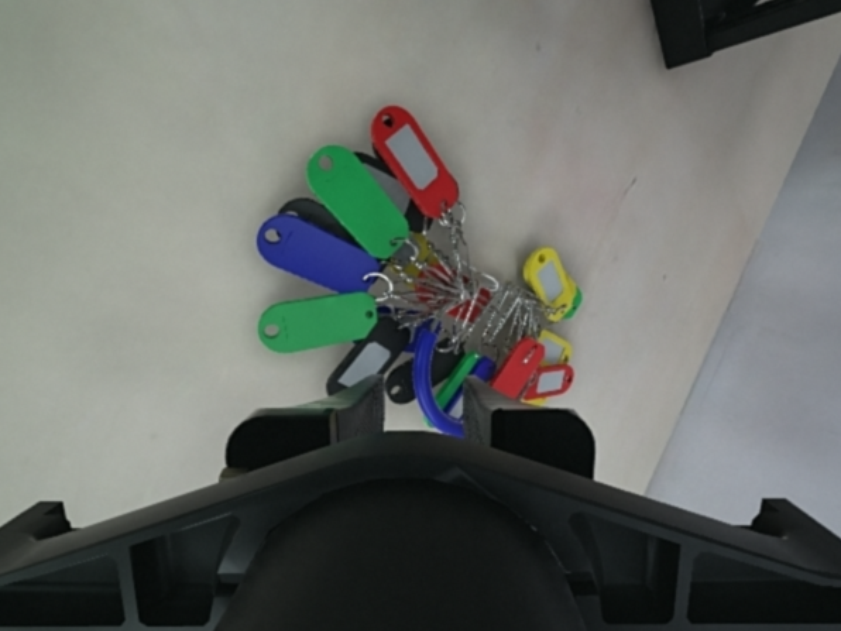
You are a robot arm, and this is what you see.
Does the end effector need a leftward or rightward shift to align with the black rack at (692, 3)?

Right

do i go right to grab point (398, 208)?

No

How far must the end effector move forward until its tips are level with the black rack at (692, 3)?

7.4 cm

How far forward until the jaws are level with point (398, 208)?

1.2 cm

